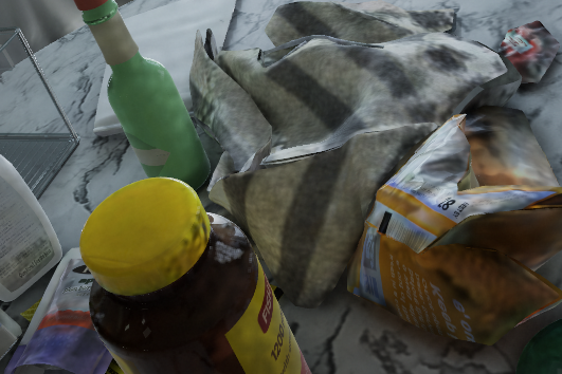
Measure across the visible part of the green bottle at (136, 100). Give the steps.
Real size ≈ 4.9 cm
Edge pixels: (114, 112), (174, 82)
Apparent size = √((174 - 114)² + (112 - 82)²) = 67 px
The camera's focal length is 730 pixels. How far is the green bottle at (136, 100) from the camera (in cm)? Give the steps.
Depth = focal length · real size / apparent size = 730 · 4.9 / 67 = 53.4 cm
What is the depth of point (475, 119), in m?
0.468
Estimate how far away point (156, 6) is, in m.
0.844
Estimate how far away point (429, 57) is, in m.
0.504
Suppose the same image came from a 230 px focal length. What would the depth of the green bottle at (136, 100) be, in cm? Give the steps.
Depth = focal length · real size / apparent size = 230 · 4.9 / 67 = 16.8 cm
